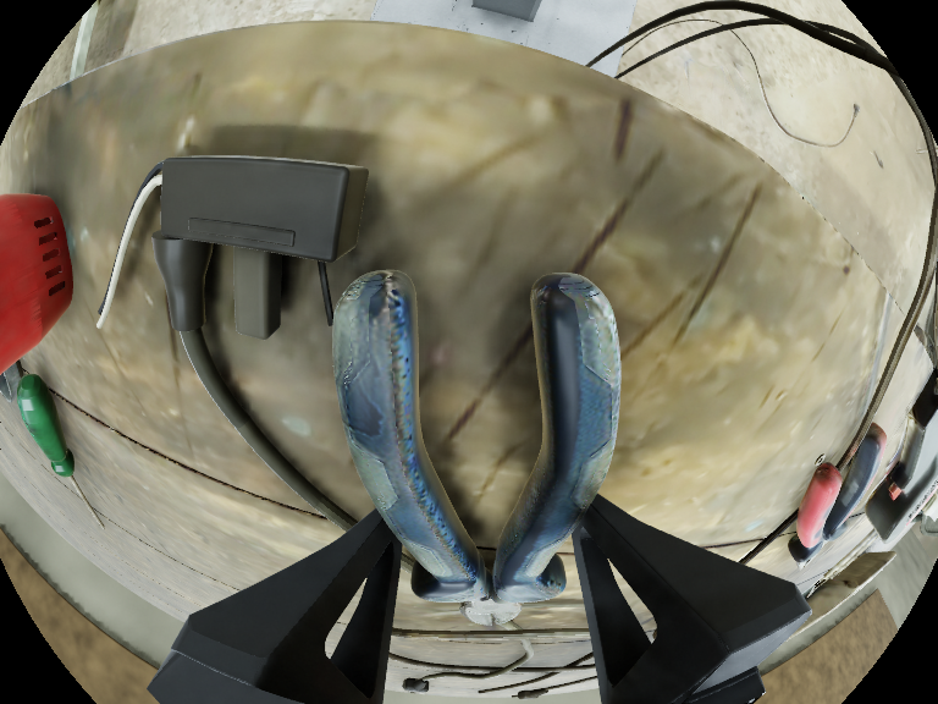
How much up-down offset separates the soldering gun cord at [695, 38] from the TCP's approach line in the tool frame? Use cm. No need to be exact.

28 cm up in the wrist view.

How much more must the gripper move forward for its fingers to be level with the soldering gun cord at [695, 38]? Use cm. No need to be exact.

17 cm more.

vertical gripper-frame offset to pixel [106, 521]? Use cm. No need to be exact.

Estimate: 12 cm down.

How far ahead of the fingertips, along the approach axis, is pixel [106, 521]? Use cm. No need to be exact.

Approximately 2 cm.

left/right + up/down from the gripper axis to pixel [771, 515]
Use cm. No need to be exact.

Move the gripper 16 cm right and 5 cm down.

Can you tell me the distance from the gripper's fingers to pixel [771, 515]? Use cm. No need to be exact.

Approximately 17 cm.

